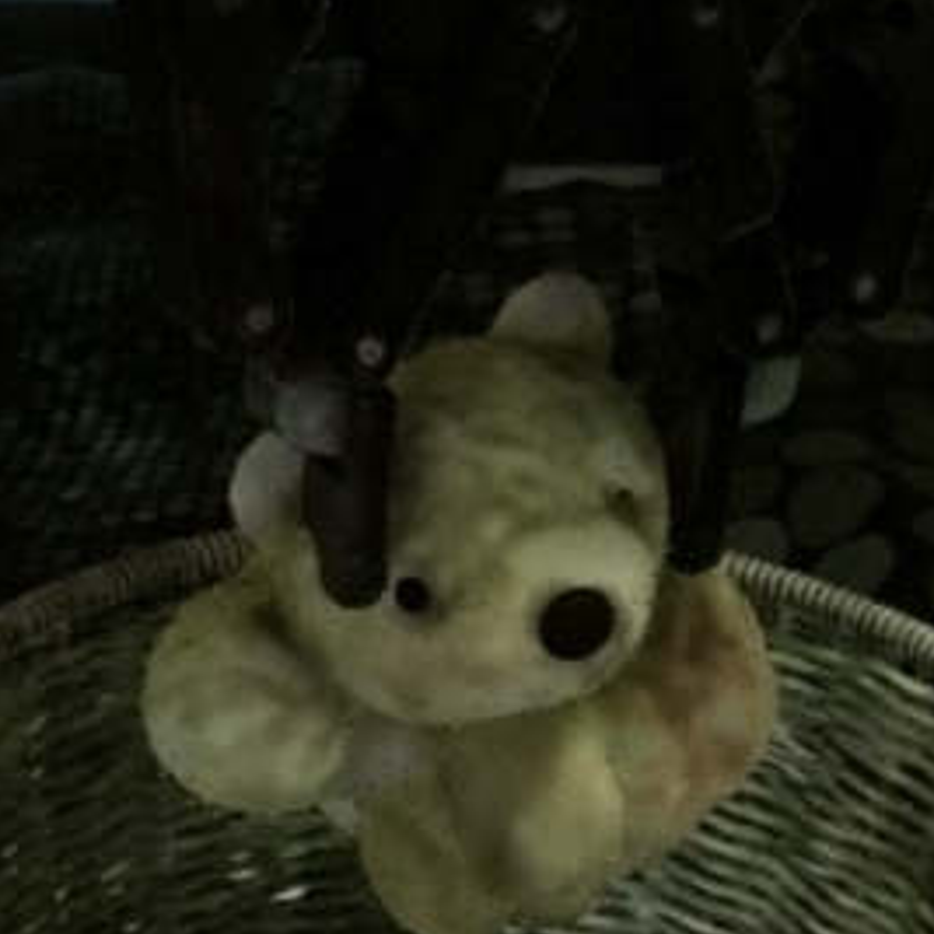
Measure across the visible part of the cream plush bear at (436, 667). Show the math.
True size ≈ 8.9 cm
Endpoints: (206, 797), (667, 538)
Size in pixels = √((667 − 206)² + (797 − 538)²) = 529 px
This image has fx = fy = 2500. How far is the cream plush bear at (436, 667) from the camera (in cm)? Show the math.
Depth = focal length × true size / size in pixels = 2500 × 8.9 / 529 = 42.1 cm
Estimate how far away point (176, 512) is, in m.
1.10
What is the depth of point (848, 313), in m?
0.41
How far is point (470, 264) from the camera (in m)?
1.31
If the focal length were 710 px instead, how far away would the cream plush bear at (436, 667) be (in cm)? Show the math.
Depth = focal length × true size / size in pixels = 710 × 8.9 / 529 = 11.9 cm
